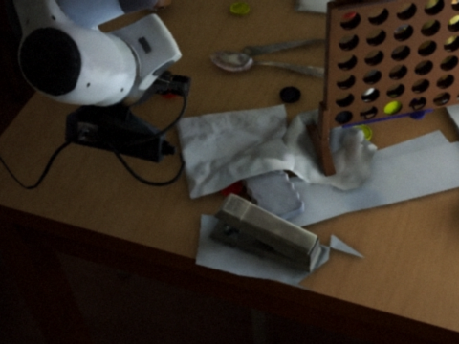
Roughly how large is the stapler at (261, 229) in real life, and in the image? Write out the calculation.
Physical size ≈ 13.9 cm
Edge pixels: (215, 213), (321, 251)
Apparent size = √((321 - 215)² + (251 - 213)²) = 113 px
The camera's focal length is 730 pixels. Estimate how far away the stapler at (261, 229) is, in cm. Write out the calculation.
Distance = focal length × physical size / apparent size = 730 × 13.9 / 113 = 89.8 cm
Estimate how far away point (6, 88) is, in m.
2.247
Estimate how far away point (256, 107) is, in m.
1.090
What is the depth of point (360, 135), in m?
1.004
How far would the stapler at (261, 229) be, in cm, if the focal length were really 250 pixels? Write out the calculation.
Distance = focal length × physical size / apparent size = 250 × 13.9 / 113 = 30.8 cm
